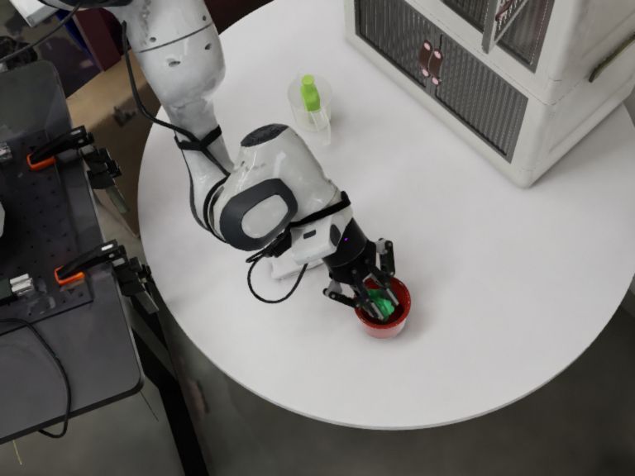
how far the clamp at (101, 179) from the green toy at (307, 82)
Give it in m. 0.39 meters
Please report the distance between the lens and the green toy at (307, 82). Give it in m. 1.48 meters
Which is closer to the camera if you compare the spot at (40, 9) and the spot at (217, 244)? The spot at (217, 244)
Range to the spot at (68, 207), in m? 1.30 meters
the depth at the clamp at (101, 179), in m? 1.42 meters
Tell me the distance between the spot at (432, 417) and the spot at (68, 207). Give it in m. 0.66 meters
